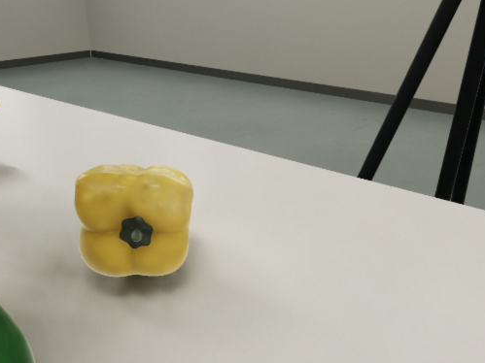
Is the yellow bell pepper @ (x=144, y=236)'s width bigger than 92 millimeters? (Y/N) N
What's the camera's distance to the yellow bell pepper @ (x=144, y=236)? 243 millimeters
